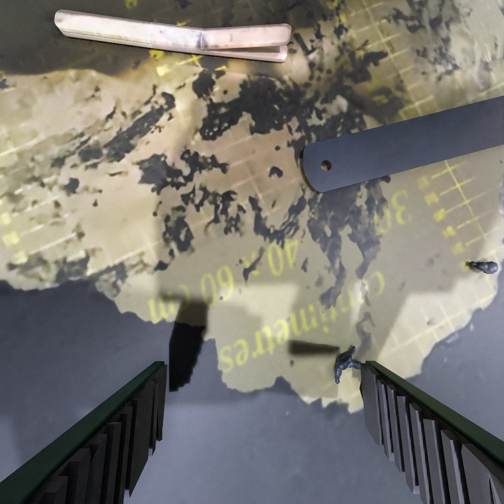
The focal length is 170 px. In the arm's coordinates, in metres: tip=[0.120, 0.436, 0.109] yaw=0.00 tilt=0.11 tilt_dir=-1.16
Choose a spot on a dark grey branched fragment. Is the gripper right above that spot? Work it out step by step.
Dark grey branched fragment: pixel (341, 363)
Spot straight below the gripper: (262, 373)
Error right in the picture ≈ 0.037 m
Error up in the picture ≈ 0.006 m
Picture right, in the arm's axes = (cos(yaw), sin(yaw)) = (cos(0.00), sin(0.00)) = (1.000, 0.000)
Picture up, in the arm's axes = (-sin(yaw), cos(yaw)) = (0.000, 1.000)
Move = error right · picture right + error up · picture up = 0.037 · (1.000, 0.000) + 0.006 · (0.000, 1.000) = (0.037, 0.006) m
New position = tip + move = (0.120, 0.436) + (0.037, 0.006) = (0.157, 0.442) m
Distance to move = √(0.037² + 0.006²) = 0.037 m
Lined up (within 0.02 m)? 0.037 ≥ 0.02, so no
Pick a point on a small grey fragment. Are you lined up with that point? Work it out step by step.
Small grey fragment: pixel (486, 266)
Spot straight below the gripper: (262, 373)
Error right in the picture ≈ 0.113 m
Error up in the picture ≈ 0.053 m
Picture right, in the arm's axes = (cos(yaw), sin(yaw)) = (cos(0.00), sin(0.00)) = (1.000, 0.000)
Picture up, in the arm's axes = (-sin(yaw), cos(yaw)) = (0.000, 1.000)
Move = error right · picture right + error up · picture up = 0.113 · (1.000, 0.000) + 0.053 · (0.000, 1.000) = (0.113, 0.053) m
New position = tip + move = (0.120, 0.436) + (0.113, 0.053) = (0.233, 0.489) m
Distance to move = √(0.113² + 0.053²) = 0.125 m
Lined up (within 0.02 m)? 0.125 ≥ 0.02, so no
